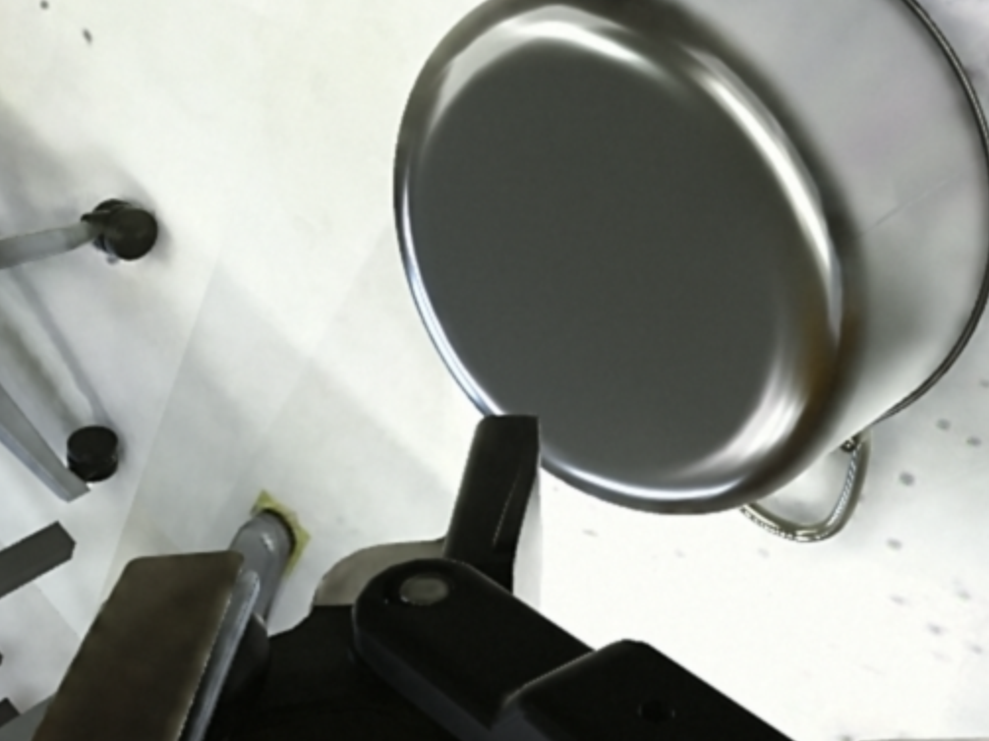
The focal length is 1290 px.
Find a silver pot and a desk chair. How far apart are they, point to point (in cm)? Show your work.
Silver pot: at (752, 268), depth ≈ 23.4 cm
Desk chair: at (93, 455), depth ≈ 164.0 cm
Difference in the image plane ≈ 77.6 cm
Depth difference = 164.0 - 23.4 = 140.6 cm
Total distance = √(difference in the image plane² + depth difference²) = √(77.6² + 140.6²) = 160.6 cm
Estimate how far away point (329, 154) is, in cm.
126.2
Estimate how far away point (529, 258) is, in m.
0.265
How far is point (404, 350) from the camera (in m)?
1.297
